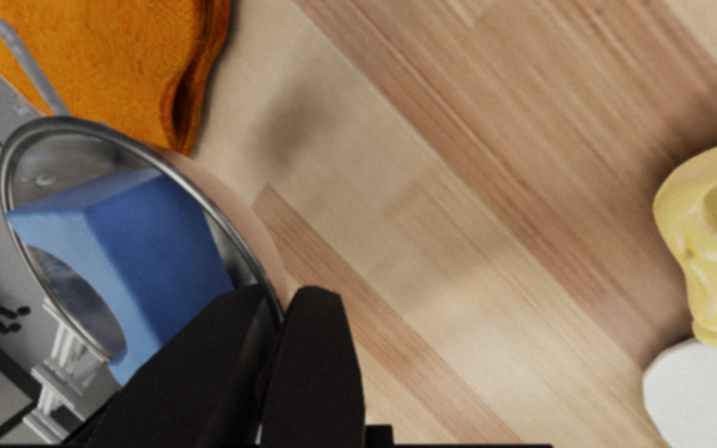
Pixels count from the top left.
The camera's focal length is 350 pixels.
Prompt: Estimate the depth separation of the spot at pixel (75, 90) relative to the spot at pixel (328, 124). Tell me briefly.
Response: About 0.026 metres further away.

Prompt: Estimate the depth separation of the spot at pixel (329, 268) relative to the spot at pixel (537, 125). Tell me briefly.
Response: About 0.054 metres further away.

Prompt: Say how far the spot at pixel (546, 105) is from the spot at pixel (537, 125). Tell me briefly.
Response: About 0.005 metres apart.

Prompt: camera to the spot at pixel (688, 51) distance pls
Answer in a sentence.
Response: Its depth is about 0.082 metres.

